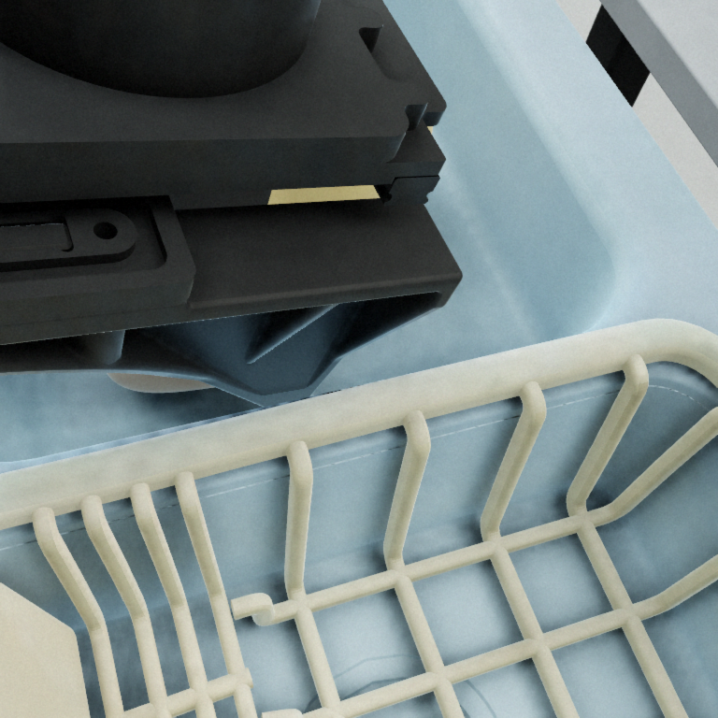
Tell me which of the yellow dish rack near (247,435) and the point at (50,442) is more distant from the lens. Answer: point at (50,442)
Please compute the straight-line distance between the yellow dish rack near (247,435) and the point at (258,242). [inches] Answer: 1.5
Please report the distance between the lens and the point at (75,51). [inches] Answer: 4.3
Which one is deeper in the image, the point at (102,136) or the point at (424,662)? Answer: point at (424,662)
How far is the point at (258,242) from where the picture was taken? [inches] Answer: 5.5
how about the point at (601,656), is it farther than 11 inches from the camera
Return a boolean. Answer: False
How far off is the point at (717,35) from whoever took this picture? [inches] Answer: 17.0
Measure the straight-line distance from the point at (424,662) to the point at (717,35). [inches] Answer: 14.9
